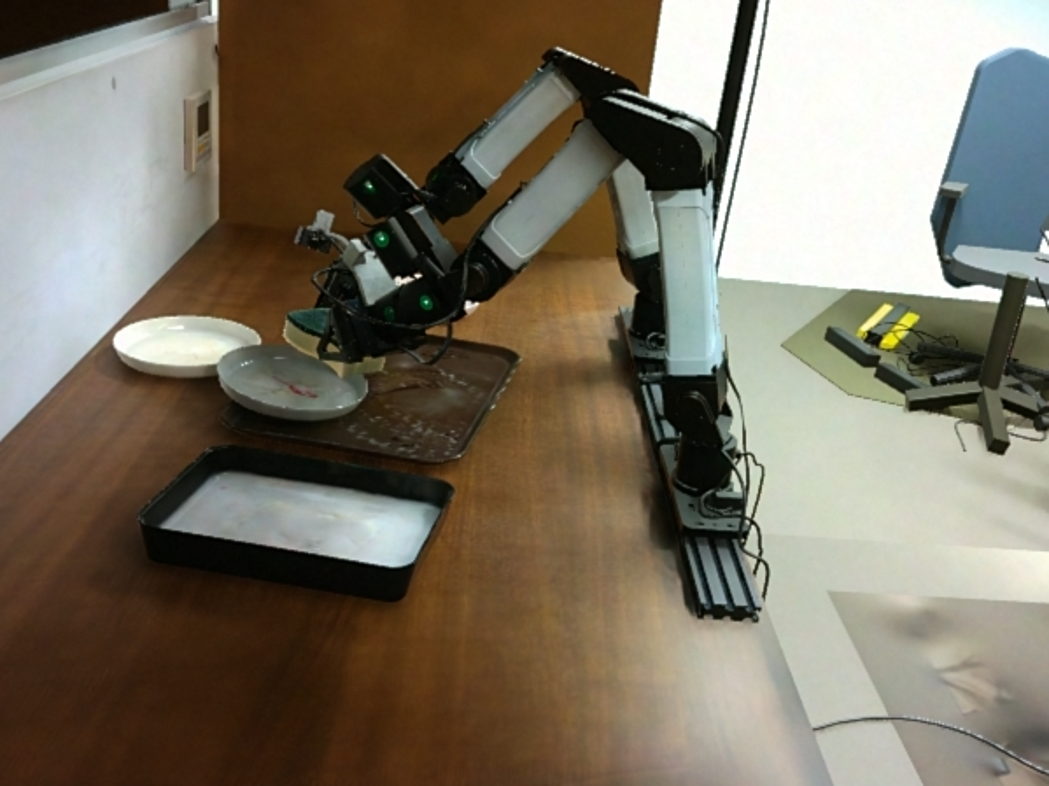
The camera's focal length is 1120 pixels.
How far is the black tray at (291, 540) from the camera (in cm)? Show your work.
Real span ~ 27.6 cm
Edges: (155, 496), (433, 543)
Apparent span = sqrt((433 - 155)**2 + (543 - 496)**2) = 282 px
Depth = focal length * real span / apparent span = 1120 * 27.6 / 282 = 109.6 cm
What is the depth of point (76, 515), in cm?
110.9
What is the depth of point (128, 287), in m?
1.635
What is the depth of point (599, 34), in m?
2.055
